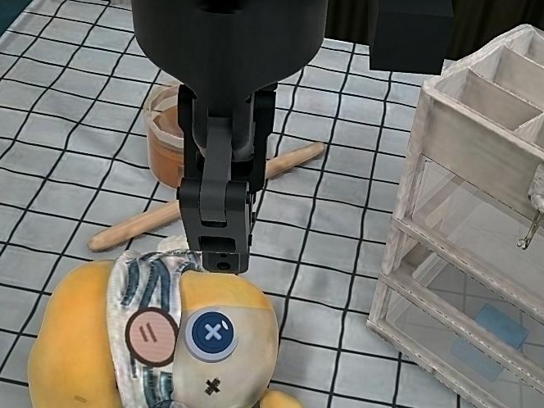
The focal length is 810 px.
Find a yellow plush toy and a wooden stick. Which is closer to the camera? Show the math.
Yellow plush toy: pixel (161, 312), depth ≈ 51.8 cm
Wooden stick: pixel (111, 239), depth ≈ 66.8 cm
Compare the depths: 51.8 < 66.8
Closer: yellow plush toy
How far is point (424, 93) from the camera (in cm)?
49.1
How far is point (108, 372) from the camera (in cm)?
51.7
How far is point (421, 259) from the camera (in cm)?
62.4
